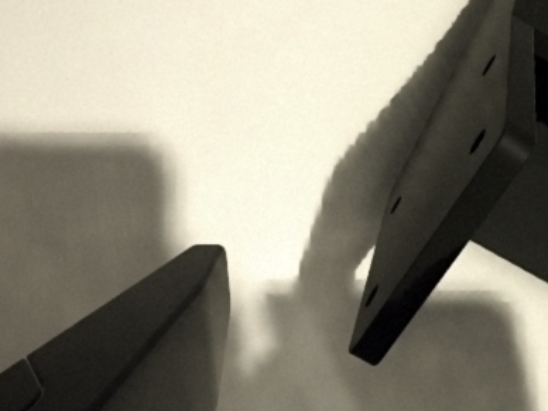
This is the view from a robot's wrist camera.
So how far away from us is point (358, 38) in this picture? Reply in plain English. 21.5 centimetres from the camera.
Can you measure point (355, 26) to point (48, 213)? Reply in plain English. Somewhere around 9.3 centimetres.
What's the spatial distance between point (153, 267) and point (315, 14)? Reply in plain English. Close to 8.0 centimetres.
